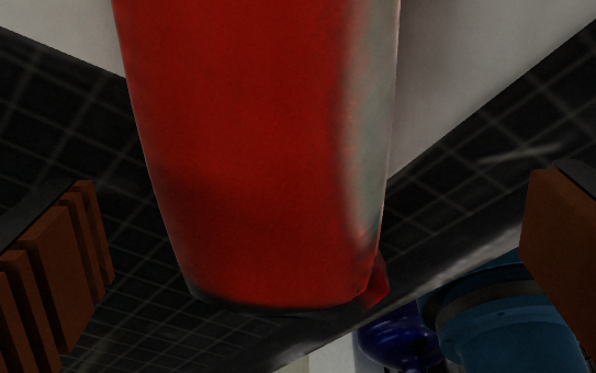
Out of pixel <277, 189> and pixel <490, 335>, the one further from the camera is pixel <490, 335>.
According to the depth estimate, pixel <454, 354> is 48.8 cm from the camera.
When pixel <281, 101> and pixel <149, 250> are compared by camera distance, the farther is pixel <149, 250>.
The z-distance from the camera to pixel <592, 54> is 8.1 cm.
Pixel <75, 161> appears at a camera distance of 9.7 cm.
